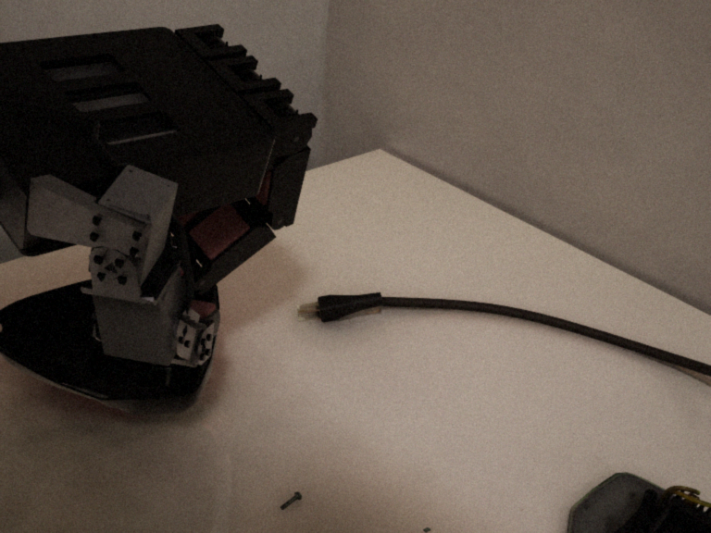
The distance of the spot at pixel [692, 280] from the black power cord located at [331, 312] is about 11.9in.
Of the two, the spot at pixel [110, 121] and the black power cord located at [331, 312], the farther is the black power cord located at [331, 312].
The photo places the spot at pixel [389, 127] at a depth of 34.6in.
